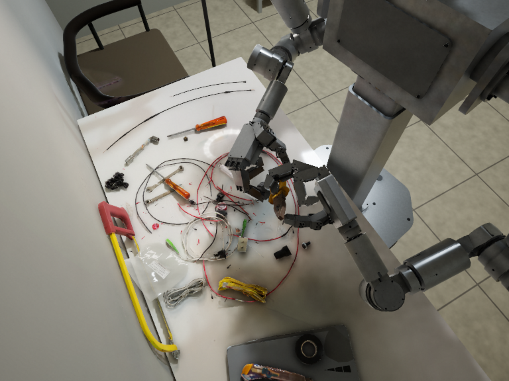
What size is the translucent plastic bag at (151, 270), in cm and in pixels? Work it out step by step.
Actual size ≈ 13.1 cm
Opposite edges: (135, 283), (174, 254)
Apparent size = sqrt((174 - 135)^2 + (283 - 254)^2) = 49 px
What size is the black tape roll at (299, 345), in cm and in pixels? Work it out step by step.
Actual size ≈ 6.8 cm
Opposite edges: (299, 359), (319, 339)
Apparent size = sqrt((319 - 299)^2 + (359 - 339)^2) = 28 px
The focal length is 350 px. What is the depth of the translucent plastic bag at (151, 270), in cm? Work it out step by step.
Depth = focal length * actual size / apparent size = 350 * 13.1 / 49 = 93.6 cm
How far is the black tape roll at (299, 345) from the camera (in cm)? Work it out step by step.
Depth = focal length * actual size / apparent size = 350 * 6.8 / 28 = 85.0 cm
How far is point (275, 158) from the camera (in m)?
1.136
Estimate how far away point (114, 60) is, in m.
1.759
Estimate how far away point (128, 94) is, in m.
1.644
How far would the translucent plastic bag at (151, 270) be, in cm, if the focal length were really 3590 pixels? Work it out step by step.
Depth = focal length * actual size / apparent size = 3590 * 13.1 / 49 = 959.8 cm
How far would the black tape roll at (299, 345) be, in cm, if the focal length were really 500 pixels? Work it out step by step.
Depth = focal length * actual size / apparent size = 500 * 6.8 / 28 = 121.4 cm
